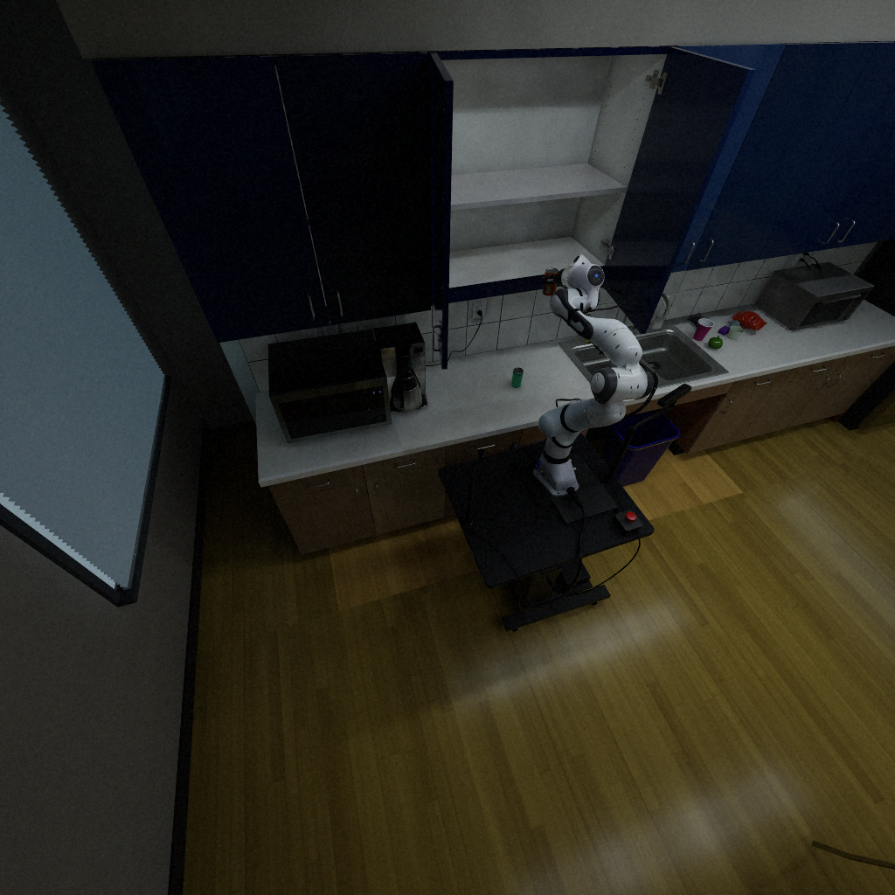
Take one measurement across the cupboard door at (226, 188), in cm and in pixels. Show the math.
Actual size ≈ 44.1 cm
Opposite edges: (154, 204), (297, 174)
Size in the image = √((297 − 154)² + (204 − 174)²) = 146 px
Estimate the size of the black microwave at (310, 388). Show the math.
Actual size ≈ 50.8 cm
Opposite edges: (269, 395), (386, 378)
Size in the image = √((386 − 269)² + (395 − 378)²) = 118 px
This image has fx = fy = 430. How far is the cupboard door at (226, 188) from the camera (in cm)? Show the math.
Distance = focal length × actual size / size in the image = 430 × 44.1 / 146 = 129.9 cm
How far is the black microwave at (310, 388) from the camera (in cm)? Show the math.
Distance = focal length × actual size / size in the image = 430 × 50.8 / 118 = 185.1 cm
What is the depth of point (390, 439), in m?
2.15
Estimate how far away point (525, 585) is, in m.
2.19
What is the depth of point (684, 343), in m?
2.74
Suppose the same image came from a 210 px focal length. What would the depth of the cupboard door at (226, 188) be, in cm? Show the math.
Distance = focal length × actual size / size in the image = 210 × 44.1 / 146 = 63.4 cm
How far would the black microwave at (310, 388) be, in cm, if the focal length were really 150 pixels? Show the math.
Distance = focal length × actual size / size in the image = 150 × 50.8 / 118 = 64.6 cm
